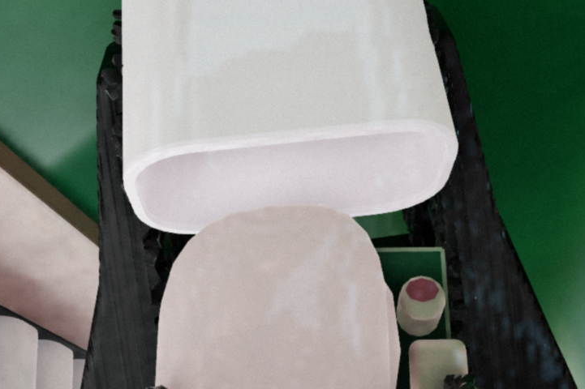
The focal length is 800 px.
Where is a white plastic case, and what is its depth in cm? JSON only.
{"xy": [217, 5], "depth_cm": 10.8}
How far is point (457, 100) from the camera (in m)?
0.118
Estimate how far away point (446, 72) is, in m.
0.117
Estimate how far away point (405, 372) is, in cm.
10.6
